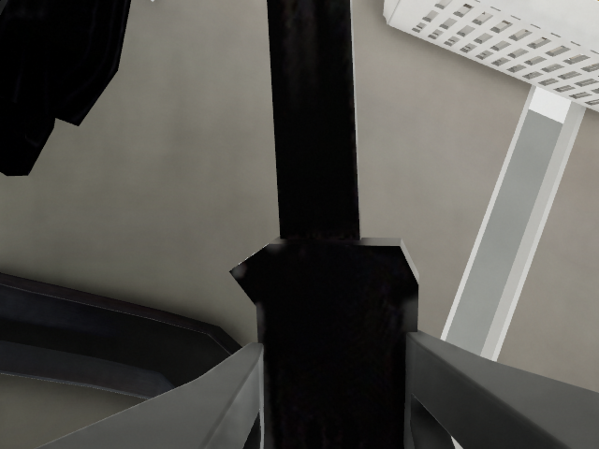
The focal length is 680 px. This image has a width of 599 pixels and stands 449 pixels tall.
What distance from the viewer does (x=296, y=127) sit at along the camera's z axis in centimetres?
12.7

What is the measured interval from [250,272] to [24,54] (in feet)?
0.37

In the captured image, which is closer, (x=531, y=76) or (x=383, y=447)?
(x=383, y=447)

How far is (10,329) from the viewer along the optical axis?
0.962 ft

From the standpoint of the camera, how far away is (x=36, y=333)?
0.29 metres

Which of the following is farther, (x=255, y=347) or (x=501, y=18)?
(x=501, y=18)

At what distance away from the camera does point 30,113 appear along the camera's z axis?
231 millimetres

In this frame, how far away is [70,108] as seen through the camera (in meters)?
0.20

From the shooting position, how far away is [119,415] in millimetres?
77

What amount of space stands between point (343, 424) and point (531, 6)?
0.548 ft

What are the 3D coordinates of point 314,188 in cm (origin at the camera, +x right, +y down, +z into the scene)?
(0.3, -0.7, 12.7)

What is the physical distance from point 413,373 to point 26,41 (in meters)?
0.15

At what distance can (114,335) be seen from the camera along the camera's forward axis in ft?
0.98

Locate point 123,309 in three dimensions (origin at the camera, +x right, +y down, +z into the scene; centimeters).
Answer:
(-8.1, 3.9, 31.1)

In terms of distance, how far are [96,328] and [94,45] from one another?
0.460 feet

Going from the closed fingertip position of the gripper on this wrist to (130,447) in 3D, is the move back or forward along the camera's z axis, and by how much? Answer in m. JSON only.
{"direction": "back", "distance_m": 0.066}

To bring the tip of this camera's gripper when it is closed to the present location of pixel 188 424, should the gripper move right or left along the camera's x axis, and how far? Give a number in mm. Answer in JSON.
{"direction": "left", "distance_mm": 18}

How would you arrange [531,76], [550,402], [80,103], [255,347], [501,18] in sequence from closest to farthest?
[550,402] < [255,347] < [80,103] < [501,18] < [531,76]

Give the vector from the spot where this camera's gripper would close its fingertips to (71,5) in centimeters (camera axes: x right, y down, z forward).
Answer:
(-7.6, -9.5, 7.7)

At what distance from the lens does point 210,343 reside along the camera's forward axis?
30.8 cm

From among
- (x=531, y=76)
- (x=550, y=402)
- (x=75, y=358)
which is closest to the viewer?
(x=550, y=402)

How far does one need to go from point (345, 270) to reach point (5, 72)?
12.2cm

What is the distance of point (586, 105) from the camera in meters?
0.35

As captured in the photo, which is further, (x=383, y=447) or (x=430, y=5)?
(x=430, y=5)

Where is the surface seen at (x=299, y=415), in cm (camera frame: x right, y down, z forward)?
(0.0, 3.6, 12.8)

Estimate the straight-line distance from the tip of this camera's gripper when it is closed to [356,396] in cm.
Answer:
0.9
